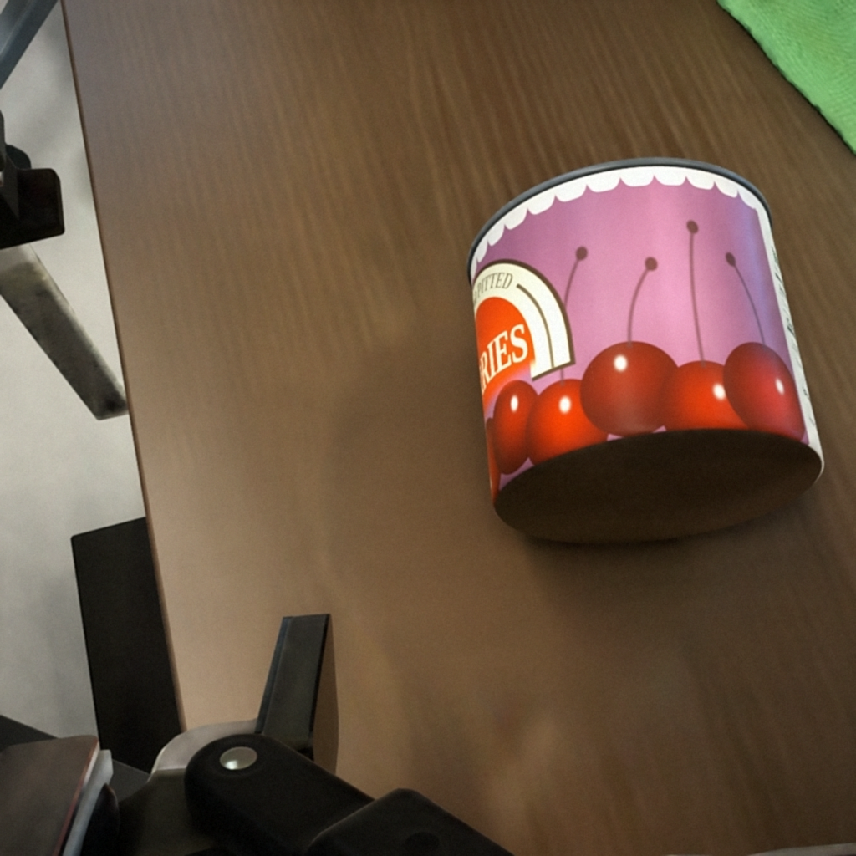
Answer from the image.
Input: how far do I still have to push forward to be even with the purple cherry can at x=666, y=299
Give it in m. Format: JSON
Output: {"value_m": 0.020}
Input: am I lined up on the purple cherry can at x=666, y=299 to within 0.02 m
Format: JSON
Output: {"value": false}
Input: How far forward, along the gripper's axis, is the point at x=684, y=787 from the tips of the jaws? Give it in m. Format: JSON
Output: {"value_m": 0.022}
Input: find the forward offset of the point at x=703, y=295 from the fingertips along the tool axis
Give it in m. Format: JSON
Output: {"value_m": 0.021}
Input: does the tool need to go right to center on the point at x=703, y=295
Format: JSON
Output: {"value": true}
Input: From the tips of the fingers, how far is it to the point at x=718, y=818? Give it in m. Format: JSON
Output: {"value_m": 0.065}
Input: With a tolerance of 0.02 m, is the gripper pointed at the point at x=684, y=787? Format: JSON
Output: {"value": false}
